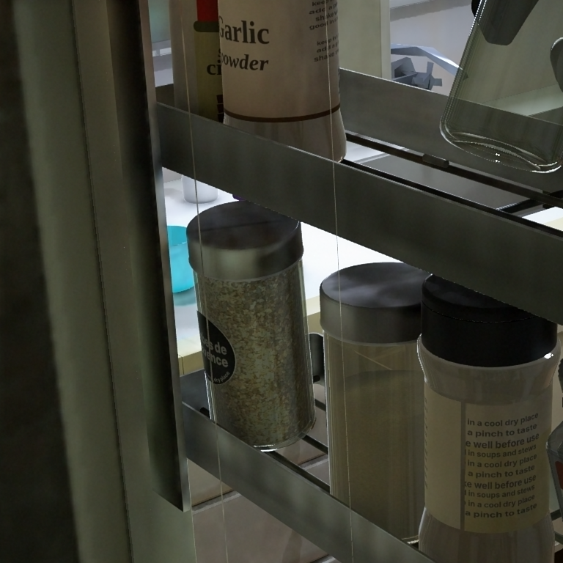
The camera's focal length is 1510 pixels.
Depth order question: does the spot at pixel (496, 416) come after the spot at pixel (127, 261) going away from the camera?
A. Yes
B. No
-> B
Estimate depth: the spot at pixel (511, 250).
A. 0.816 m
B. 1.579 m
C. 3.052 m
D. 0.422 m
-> D
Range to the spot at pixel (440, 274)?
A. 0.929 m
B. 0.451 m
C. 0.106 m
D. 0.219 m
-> B
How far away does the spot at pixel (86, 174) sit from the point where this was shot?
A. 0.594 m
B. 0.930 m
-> A
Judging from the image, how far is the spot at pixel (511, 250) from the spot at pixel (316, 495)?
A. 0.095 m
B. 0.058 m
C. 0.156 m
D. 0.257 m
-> C
